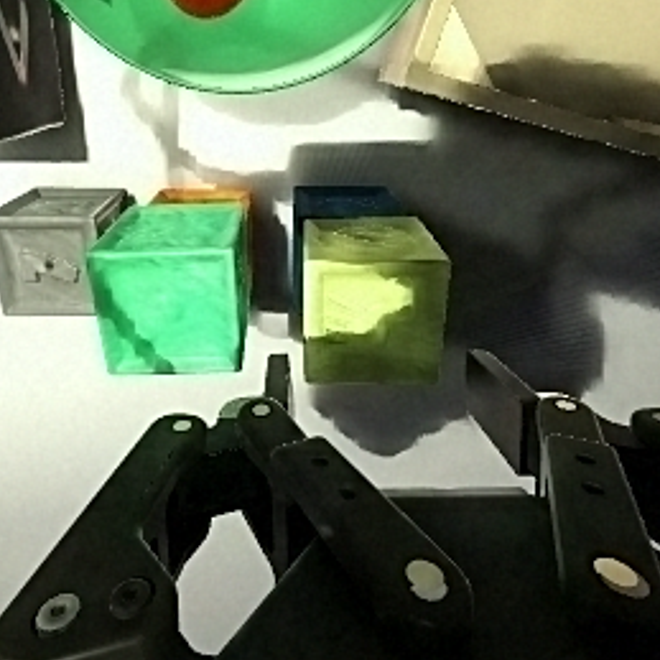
From where this photo was taken, how far away is the point at column 638, row 541 (centimetres)? Reply in plain English. From where the picture was taken, the point at column 638, row 541 is about 8.1 cm away.
What's the depth to the point at column 202, row 403 (centimetres)? Reply in plain English. The range from the camera to the point at column 202, row 403 is 33.2 cm.
Out of the green block located at column 189, row 309 and the point at column 551, row 600, which one is the farther away? Reply in plain English. Given the green block located at column 189, row 309 and the point at column 551, row 600, the farther one from the lens is the green block located at column 189, row 309.
Need depth of the yellow-green block located at column 388, row 279 from the camera. In centimetres, please. Reply in plain English. From where the picture was taken, the yellow-green block located at column 388, row 279 is about 17.4 cm away.
